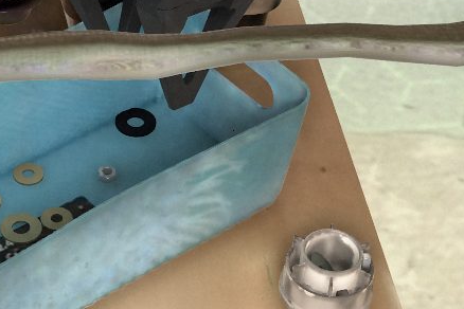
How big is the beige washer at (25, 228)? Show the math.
Actual size ≈ 2.3 cm
Opposite edges: (0, 228), (42, 228)
Size in pixels = 42 − 0 = 42 px
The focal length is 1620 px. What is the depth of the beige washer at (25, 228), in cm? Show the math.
Depth = focal length × actual size / size in pixels = 1620 × 2.3 / 42 = 88.7 cm
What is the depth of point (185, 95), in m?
0.82
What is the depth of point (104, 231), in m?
0.81
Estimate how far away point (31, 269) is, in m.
0.78
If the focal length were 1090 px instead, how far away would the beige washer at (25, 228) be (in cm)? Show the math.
Depth = focal length × actual size / size in pixels = 1090 × 2.3 / 42 = 59.7 cm
